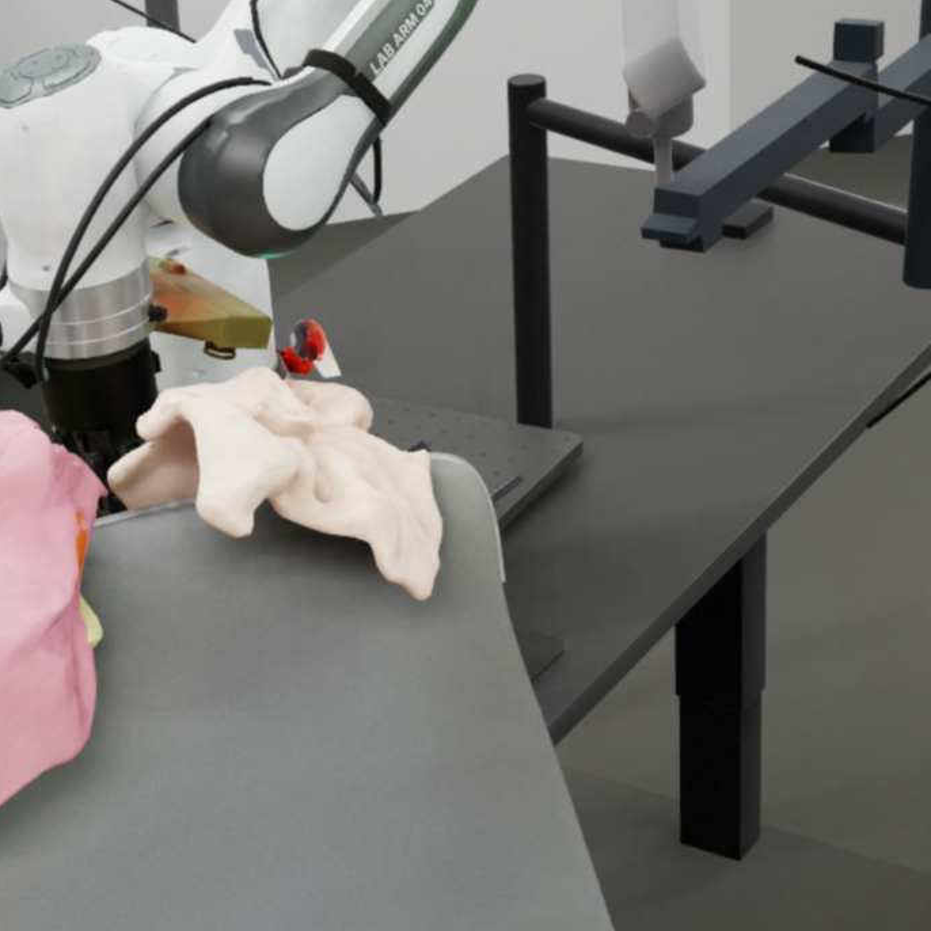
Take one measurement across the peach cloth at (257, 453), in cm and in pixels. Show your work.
Physical size ≈ 18.4 cm
Edge pixels: (138, 417), (438, 509)
Size in pixels = sqrt((438 - 138)^2 + (509 - 417)^2) = 314 px
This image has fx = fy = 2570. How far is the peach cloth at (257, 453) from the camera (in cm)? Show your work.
Distance from the camera = focal length * physical size / size in pixels = 2570 * 18.4 / 314 = 150.6 cm
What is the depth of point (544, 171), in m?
2.12
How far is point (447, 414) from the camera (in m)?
2.22
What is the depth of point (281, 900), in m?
1.46
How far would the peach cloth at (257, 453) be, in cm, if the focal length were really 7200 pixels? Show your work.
Distance from the camera = focal length * physical size / size in pixels = 7200 * 18.4 / 314 = 421.9 cm
